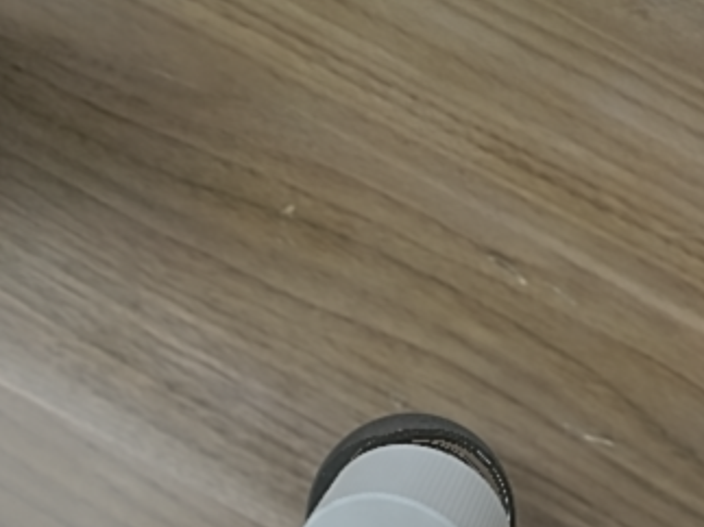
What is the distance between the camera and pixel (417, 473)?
7 inches
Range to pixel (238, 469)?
11 inches
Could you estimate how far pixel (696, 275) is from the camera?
11 inches
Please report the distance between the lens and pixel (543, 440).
11 inches
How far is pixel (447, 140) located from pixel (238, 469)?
4 inches
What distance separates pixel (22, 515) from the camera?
10 inches
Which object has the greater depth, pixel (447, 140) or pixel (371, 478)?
Pixel (447, 140)
